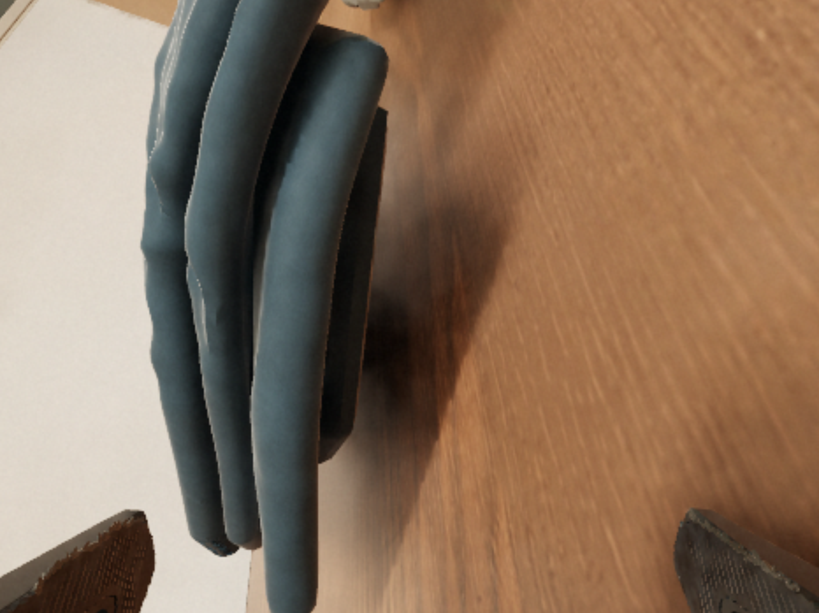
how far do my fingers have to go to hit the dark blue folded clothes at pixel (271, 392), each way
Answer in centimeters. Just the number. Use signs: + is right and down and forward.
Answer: [-3.7, -0.1, 4.9]
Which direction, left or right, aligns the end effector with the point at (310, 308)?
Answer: left
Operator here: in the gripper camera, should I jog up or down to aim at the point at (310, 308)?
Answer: up
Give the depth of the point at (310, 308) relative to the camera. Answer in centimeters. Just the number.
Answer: 13.0
